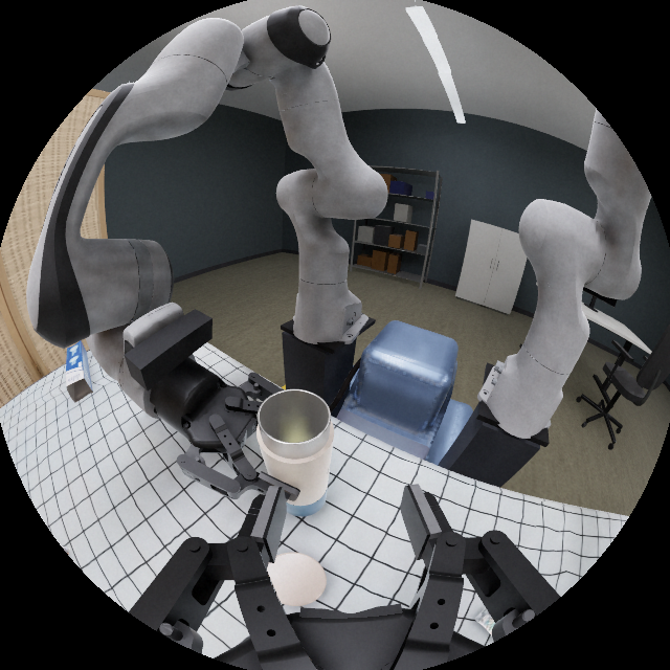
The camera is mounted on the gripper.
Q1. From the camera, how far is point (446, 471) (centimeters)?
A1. Approximately 28.2 cm.

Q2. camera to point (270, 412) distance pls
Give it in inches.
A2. 7.3 in or so.

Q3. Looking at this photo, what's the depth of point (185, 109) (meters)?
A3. The depth is 0.127 m.

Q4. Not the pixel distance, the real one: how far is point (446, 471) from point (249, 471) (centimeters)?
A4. Somewhere around 27.4 cm.

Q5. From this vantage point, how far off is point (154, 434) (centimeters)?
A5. Maybe 28.5 cm.

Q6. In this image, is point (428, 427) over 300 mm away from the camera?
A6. yes

